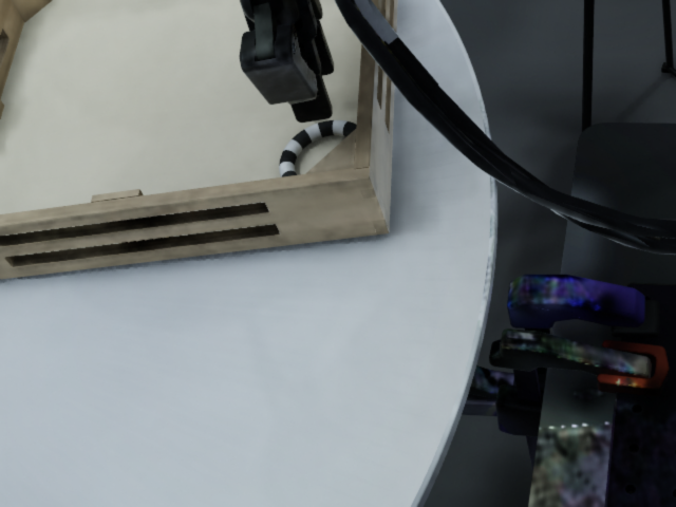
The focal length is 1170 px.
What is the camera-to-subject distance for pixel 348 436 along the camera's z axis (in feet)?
1.995

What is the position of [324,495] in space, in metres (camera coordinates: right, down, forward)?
(-0.007, 0.122, 0.591)

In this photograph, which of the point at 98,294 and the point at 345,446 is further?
the point at 98,294

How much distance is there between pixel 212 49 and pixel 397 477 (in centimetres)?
36.2

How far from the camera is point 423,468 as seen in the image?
0.586 m

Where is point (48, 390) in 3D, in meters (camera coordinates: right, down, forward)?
(-0.167, 0.079, 0.677)

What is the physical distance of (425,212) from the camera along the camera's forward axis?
68.4cm

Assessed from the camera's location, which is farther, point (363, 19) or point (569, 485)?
point (569, 485)

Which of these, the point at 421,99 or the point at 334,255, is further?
the point at 334,255

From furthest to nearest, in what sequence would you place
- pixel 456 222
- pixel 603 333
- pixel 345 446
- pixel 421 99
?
pixel 603 333
pixel 456 222
pixel 345 446
pixel 421 99

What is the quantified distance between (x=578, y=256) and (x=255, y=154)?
221 mm

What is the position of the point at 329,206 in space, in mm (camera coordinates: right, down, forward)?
(-5, -26, 660)

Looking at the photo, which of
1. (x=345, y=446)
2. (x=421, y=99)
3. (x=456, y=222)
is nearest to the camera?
(x=421, y=99)

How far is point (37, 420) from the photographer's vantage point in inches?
26.23

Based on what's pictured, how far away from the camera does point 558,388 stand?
2.347ft

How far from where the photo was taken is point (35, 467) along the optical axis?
64.7 cm

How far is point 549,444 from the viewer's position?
695 millimetres

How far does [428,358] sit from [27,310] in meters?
0.257

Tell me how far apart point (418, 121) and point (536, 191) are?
404 mm

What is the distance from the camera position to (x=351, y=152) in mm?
654

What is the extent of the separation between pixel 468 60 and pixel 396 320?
0.650ft

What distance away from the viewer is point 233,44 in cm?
81.3

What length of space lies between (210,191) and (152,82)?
0.589 ft
